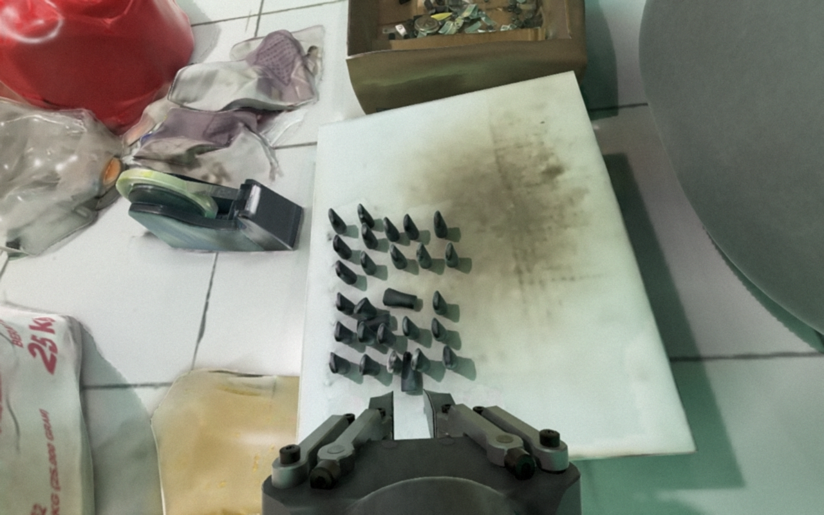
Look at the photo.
Say whether the point at (395, 421) is less than 20 mm from the pincer tips.
no
How far ahead along the tool axis is the black tape dispenser near (171, 214) from the TCP (mm)?
185 mm
Would a 170 mm advance of the TCP along its approach vector fall short of the point at (657, 2)?
no
Work out how far the gripper fingertips are from the point at (250, 427). [mm]
204 mm
